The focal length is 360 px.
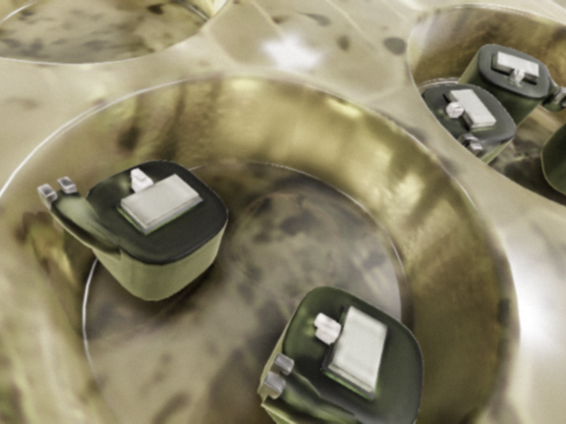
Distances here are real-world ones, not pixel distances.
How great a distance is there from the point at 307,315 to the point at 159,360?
42mm

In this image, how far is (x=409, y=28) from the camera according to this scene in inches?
5.00

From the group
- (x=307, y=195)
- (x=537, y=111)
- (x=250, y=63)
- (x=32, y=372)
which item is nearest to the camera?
(x=32, y=372)

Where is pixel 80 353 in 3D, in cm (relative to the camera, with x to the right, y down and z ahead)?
(-5.0, 3.5, 8.6)

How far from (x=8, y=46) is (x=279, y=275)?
14.2cm

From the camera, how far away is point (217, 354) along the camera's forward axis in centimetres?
9.2

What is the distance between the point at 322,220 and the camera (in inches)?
4.69

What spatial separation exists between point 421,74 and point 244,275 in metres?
0.123

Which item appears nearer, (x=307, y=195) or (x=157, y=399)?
(x=157, y=399)

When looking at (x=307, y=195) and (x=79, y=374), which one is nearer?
(x=79, y=374)

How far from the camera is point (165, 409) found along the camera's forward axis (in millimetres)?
84

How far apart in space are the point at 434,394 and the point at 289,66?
9.2 cm

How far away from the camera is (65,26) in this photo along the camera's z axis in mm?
150

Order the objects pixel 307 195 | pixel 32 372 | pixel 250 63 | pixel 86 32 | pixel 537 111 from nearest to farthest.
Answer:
pixel 32 372
pixel 250 63
pixel 307 195
pixel 86 32
pixel 537 111

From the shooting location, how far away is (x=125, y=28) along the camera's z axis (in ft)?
0.509

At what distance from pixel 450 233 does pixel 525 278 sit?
2.1 cm

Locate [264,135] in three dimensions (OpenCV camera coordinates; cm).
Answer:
(-0.6, -2.5, 11.8)

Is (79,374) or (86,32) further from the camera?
(86,32)

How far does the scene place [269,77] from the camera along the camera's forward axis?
102 mm

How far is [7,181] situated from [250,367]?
7.0cm

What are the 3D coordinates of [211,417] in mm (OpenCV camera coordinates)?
(-17, 49, 85)

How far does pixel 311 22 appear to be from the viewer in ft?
0.381

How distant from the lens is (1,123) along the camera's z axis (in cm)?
7.8
